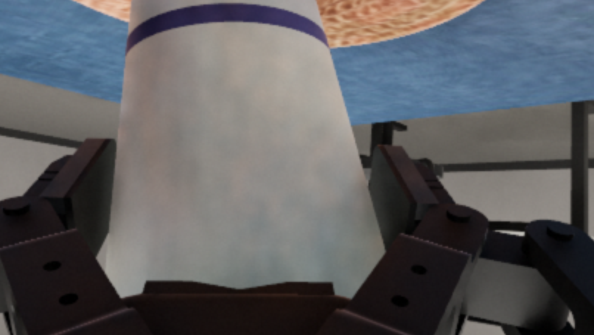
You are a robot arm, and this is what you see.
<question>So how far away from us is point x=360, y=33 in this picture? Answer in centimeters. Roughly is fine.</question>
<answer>21</answer>
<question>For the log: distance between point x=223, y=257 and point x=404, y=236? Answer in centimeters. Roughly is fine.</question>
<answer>4</answer>
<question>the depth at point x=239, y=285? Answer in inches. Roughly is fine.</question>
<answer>4</answer>
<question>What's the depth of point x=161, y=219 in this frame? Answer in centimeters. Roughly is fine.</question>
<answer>11</answer>
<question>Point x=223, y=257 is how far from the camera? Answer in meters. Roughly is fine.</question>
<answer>0.11</answer>
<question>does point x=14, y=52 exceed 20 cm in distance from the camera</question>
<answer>yes</answer>
